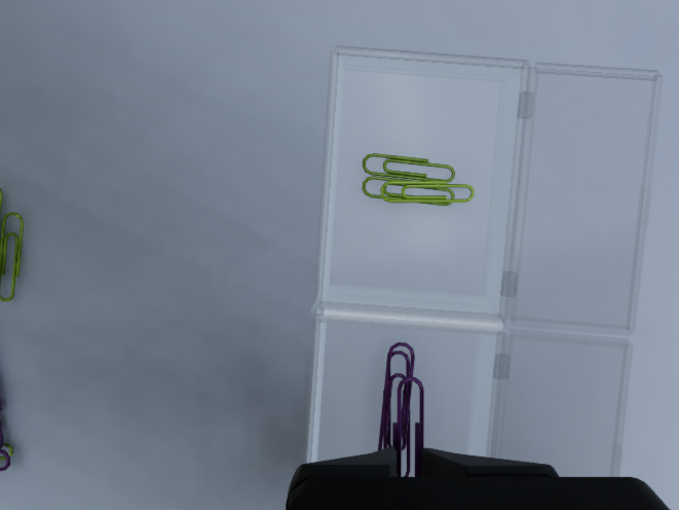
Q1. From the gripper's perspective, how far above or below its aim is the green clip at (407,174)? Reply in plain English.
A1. To bring the jaws onto the green clip at (407,174) vertically in the wrist view, the gripper should travel 93 millimetres up.

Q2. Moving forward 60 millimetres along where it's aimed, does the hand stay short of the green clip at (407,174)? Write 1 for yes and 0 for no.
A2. 0

